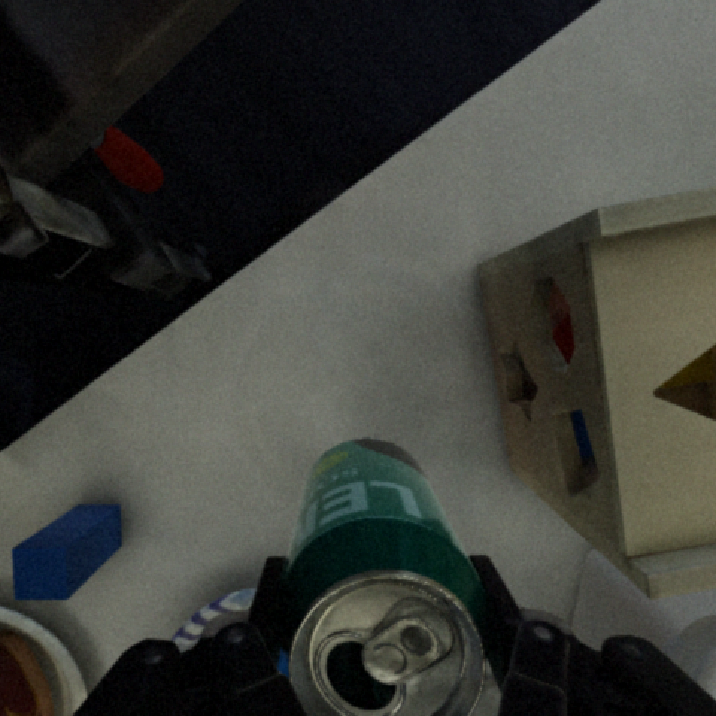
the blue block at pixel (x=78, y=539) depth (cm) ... 25.6
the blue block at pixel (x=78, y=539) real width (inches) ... 1.6
